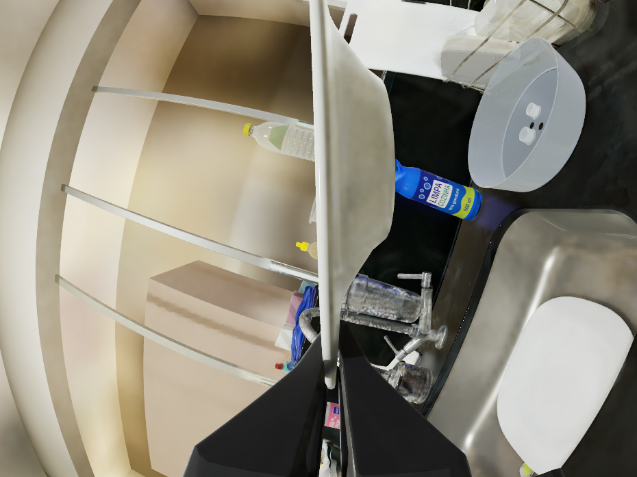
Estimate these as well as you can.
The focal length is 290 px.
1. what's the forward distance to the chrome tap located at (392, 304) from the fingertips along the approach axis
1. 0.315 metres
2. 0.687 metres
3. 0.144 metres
1
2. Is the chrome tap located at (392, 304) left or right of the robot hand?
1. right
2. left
1
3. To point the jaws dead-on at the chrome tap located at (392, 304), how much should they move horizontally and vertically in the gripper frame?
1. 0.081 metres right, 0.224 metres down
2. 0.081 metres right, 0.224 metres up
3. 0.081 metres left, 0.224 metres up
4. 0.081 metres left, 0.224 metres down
1
